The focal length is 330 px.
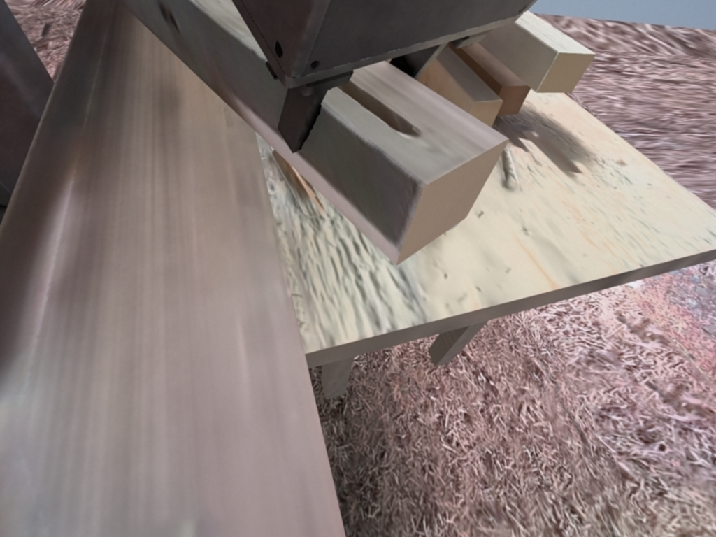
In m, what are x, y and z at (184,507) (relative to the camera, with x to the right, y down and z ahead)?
(-0.076, 0.104, 0.143)

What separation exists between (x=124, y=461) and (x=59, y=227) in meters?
0.163

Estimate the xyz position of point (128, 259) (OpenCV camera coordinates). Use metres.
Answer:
(-0.148, -0.006, 0.211)

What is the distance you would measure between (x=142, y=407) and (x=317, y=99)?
181 millimetres

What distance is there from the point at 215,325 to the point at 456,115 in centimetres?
19.1

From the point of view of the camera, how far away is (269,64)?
0.416 ft

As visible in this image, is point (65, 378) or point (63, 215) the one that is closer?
point (65, 378)

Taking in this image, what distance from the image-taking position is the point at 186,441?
157 mm

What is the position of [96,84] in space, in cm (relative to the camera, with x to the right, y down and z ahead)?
(-25.4, -17.8, 31.8)

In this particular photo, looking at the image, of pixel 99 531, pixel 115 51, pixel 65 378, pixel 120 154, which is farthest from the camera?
pixel 115 51

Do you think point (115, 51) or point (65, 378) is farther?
point (115, 51)

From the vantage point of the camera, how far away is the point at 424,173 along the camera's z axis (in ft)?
0.530

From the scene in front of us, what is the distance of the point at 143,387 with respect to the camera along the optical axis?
0.169m

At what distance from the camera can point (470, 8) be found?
5.81 inches

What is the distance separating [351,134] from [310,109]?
1.04 inches

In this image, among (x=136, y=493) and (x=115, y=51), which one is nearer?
(x=136, y=493)

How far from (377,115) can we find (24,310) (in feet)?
0.764

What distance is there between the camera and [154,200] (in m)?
0.242

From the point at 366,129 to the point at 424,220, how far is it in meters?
0.060

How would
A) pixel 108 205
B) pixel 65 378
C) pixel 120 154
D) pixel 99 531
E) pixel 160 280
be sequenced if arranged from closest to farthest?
pixel 99 531, pixel 65 378, pixel 160 280, pixel 108 205, pixel 120 154

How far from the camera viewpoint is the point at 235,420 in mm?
165

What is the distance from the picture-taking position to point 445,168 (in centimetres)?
16.6

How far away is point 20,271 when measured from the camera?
0.198 meters
